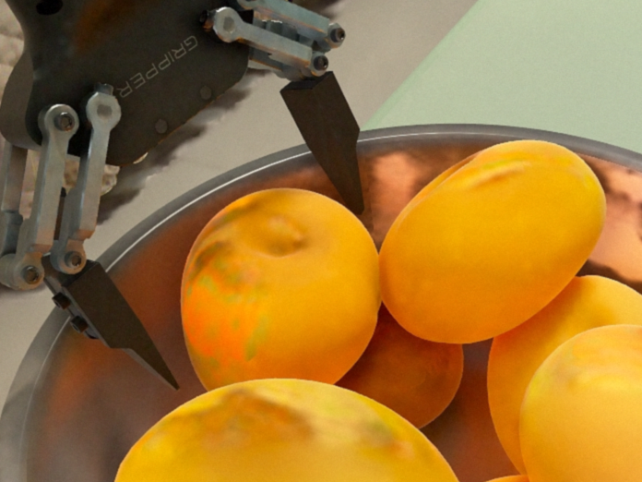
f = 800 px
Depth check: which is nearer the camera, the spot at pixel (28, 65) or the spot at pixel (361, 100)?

the spot at pixel (28, 65)

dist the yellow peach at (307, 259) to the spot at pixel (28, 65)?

~0.108 m

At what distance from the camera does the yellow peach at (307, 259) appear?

~0.277 m

